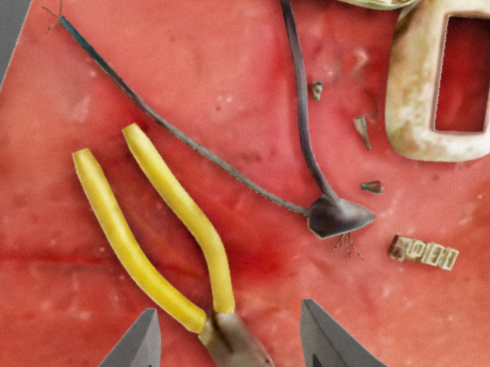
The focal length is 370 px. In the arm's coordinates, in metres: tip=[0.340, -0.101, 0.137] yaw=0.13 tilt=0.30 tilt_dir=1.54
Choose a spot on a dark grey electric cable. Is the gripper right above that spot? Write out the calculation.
Dark grey electric cable: pixel (322, 211)
Going straight down, the gripper lands at: (217, 239)
Error right in the picture ≈ 0.055 m
Error up in the picture ≈ 0.011 m
Picture right, in the arm's axes = (cos(yaw), sin(yaw)) = (cos(0.13), sin(0.13)) = (0.992, 0.130)
Picture up, in the arm's axes = (-sin(yaw), cos(yaw)) = (-0.130, 0.992)
Move = error right · picture right + error up · picture up = 0.055 · (0.992, 0.130) + 0.011 · (-0.130, 0.992) = (0.053, 0.018) m
New position = tip + move = (0.340, -0.101) + (0.053, 0.018) = (0.393, -0.083) m
Distance to move = √(0.053² + 0.018²) = 0.056 m
Lined up (within 0.02 m)? 0.056 ≥ 0.02, so no
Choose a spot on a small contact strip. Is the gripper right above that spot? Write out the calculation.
Small contact strip: pixel (447, 259)
Going straight down, the gripper lands at: (217, 239)
Error right in the picture ≈ 0.126 m
Error up in the picture ≈ -0.021 m
Picture right, in the arm's axes = (cos(yaw), sin(yaw)) = (cos(0.13), sin(0.13)) = (0.992, 0.130)
Picture up, in the arm's axes = (-sin(yaw), cos(yaw)) = (-0.130, 0.992)
Move = error right · picture right + error up · picture up = 0.126 · (0.992, 0.130) + (-0.021) · (-0.130, 0.992) = (0.128, -0.004) m
New position = tip + move = (0.340, -0.101) + (0.128, -0.004) = (0.468, -0.105) m
Distance to move = √(0.128² + (-0.004)²) = 0.128 m
Lined up (within 0.02 m)? 0.128 ≥ 0.02, so no
